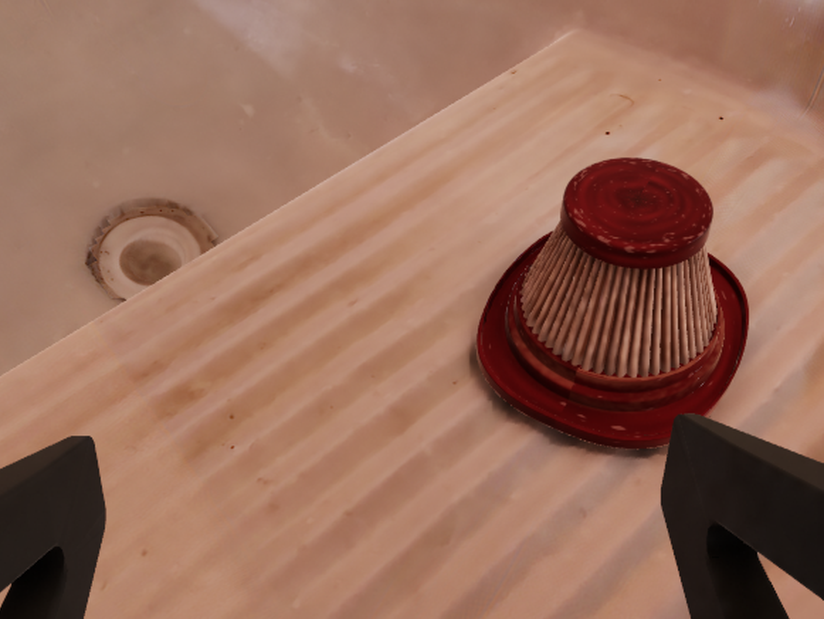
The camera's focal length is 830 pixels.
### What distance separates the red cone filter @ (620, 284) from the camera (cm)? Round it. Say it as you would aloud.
Twenty-seven centimetres

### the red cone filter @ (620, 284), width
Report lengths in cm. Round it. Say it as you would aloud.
Nine centimetres

